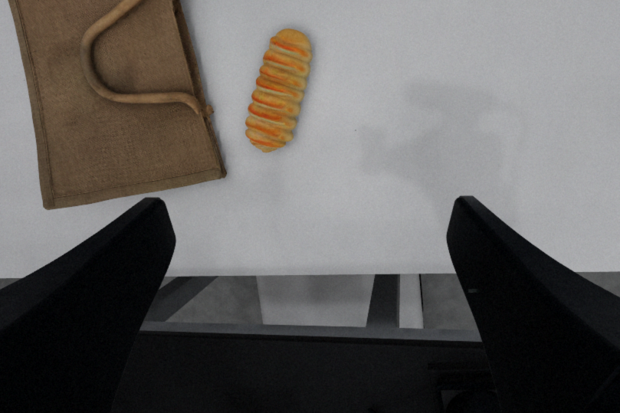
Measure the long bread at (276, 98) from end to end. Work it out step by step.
Physical size ≈ 16.3 cm
Edges: (262, 151), (295, 29)
Apparent size = √((295 - 262)² + (151 - 29)²) = 126 px
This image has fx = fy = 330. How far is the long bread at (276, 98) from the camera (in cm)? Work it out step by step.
Distance from the camera = focal length · physical size / apparent size = 330 · 16.3 / 126 = 42.7 cm
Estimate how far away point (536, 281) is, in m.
0.076
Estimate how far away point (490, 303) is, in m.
0.095
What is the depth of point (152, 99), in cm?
45.8
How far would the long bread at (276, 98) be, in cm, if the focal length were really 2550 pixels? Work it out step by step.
Distance from the camera = focal length · physical size / apparent size = 2550 · 16.3 / 126 = 329.9 cm
